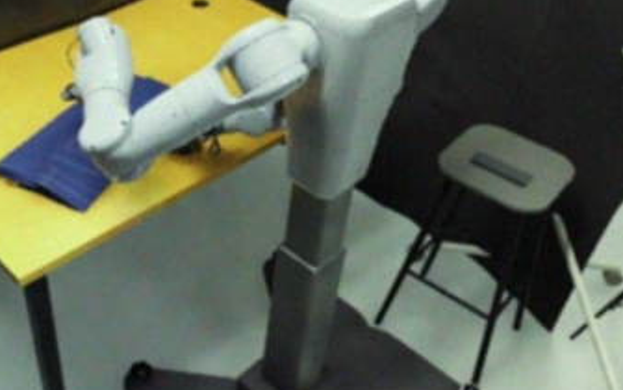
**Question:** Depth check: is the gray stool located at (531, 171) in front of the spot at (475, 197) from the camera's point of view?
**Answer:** Yes

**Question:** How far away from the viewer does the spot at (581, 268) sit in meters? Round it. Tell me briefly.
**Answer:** The depth is 2.2 m.

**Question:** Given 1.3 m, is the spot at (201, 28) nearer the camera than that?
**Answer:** No

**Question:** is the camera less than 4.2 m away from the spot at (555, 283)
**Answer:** Yes

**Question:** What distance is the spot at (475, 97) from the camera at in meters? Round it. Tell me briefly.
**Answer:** I'd say 2.3 m.

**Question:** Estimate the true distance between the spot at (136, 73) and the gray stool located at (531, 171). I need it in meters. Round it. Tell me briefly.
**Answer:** Best guess: 1.1 m.

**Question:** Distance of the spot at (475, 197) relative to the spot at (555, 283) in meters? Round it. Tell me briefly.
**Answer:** About 0.4 m.

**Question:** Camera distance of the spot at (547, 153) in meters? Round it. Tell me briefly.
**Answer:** About 2.0 m from the camera.

